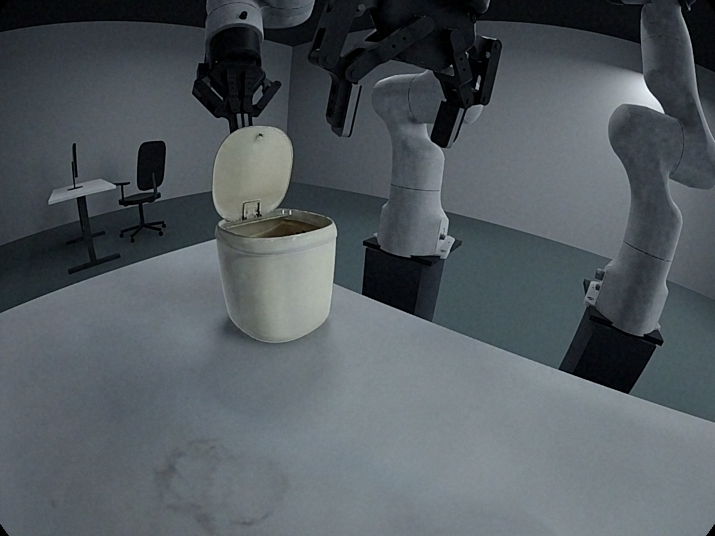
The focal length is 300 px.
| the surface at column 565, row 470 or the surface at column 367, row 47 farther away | The surface at column 565, row 470. |
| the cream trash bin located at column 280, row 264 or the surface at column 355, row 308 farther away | The surface at column 355, row 308. |
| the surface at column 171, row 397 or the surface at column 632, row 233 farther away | The surface at column 632, row 233. |
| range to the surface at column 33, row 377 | 194 millimetres. |
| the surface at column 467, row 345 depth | 360 millimetres. |
